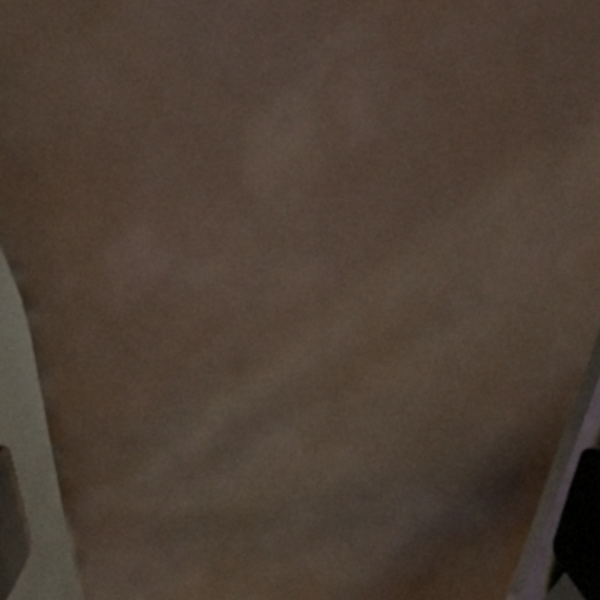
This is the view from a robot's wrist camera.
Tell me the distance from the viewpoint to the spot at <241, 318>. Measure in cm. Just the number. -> 6.0
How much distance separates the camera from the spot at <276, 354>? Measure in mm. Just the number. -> 63
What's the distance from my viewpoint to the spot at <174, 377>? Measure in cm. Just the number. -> 6.0
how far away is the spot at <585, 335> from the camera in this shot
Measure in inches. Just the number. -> 3.0
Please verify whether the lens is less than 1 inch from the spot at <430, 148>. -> No.
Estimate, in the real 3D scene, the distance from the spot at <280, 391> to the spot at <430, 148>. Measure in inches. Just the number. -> 1.4
